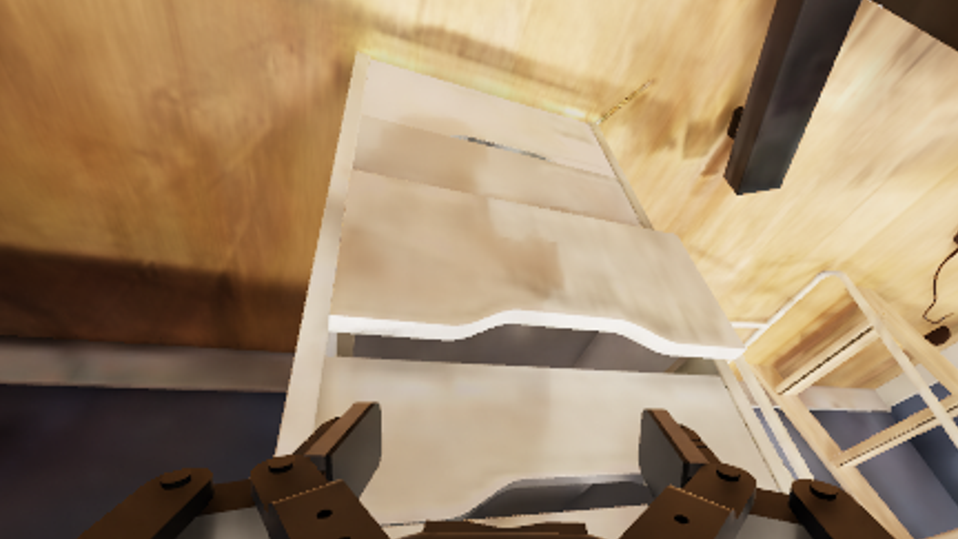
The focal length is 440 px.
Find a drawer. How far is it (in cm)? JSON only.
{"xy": [546, 143], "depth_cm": 59.6}
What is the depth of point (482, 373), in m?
0.310
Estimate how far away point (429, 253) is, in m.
0.320
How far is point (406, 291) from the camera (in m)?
0.288
